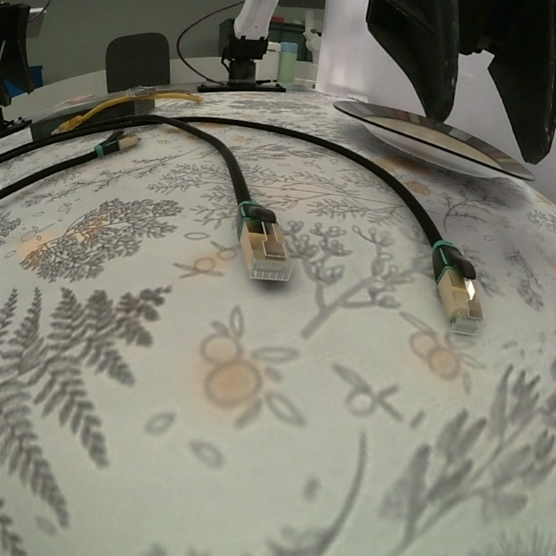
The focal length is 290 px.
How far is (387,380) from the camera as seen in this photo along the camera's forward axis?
0.065 metres

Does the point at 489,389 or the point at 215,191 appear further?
the point at 215,191

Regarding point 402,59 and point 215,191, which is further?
point 215,191

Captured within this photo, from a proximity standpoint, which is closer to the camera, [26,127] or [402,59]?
[402,59]

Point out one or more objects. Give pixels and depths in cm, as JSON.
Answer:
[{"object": "yellow ethernet cable", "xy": [124, 98], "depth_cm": 24.7}, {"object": "black cable plug", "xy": [462, 287], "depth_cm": 7.9}, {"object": "brown rimmed plate", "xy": [413, 126], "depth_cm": 29.7}, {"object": "outer black ethernet cable", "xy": [427, 221], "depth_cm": 11.5}]

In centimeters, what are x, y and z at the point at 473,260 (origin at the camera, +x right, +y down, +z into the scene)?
(8.9, -0.8, 10.9)

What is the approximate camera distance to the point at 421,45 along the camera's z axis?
0.252 ft

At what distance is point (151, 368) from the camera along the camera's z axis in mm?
62

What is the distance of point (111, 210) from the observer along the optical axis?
0.115m

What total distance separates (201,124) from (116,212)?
0.591 feet

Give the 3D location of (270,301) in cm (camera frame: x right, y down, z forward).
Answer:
(-0.2, 0.7, 8.2)

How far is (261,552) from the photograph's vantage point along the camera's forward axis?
0.114ft

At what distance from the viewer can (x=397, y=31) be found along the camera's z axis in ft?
0.308

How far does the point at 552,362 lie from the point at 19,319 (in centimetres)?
18.6

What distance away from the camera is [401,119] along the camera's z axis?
30.0cm

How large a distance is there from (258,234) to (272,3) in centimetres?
53.2

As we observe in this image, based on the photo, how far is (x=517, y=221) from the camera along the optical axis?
155mm

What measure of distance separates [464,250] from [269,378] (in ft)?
0.358
